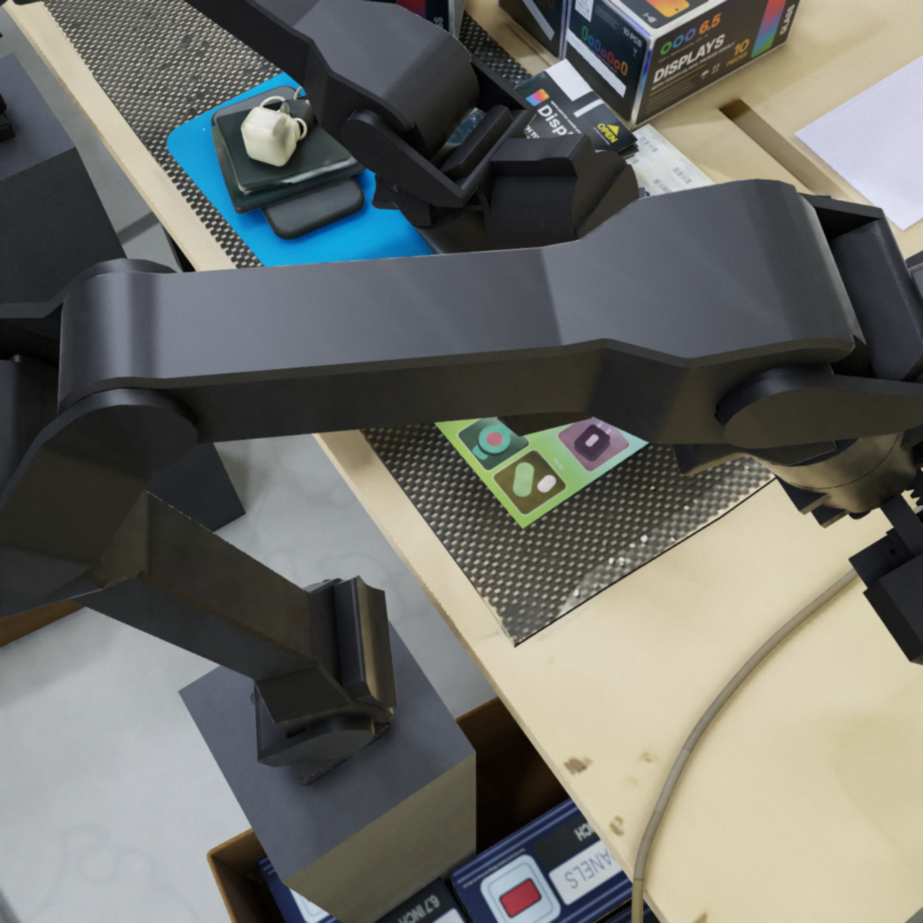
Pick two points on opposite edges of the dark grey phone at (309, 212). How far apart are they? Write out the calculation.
Real span ≈ 8.1 cm
Opposite edges: (269, 226), (364, 193)
Span in the image = √((364 - 269)² + (226 - 193)²) = 101 px
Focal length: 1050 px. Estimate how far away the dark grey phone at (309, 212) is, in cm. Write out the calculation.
Distance = focal length · real span / span in the image = 1050 · 8.1 / 101 = 84.2 cm
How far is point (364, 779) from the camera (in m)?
0.655
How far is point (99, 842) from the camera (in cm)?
136.1
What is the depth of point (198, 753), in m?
1.413
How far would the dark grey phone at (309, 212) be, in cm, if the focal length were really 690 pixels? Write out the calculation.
Distance = focal length · real span / span in the image = 690 · 8.1 / 101 = 55.3 cm
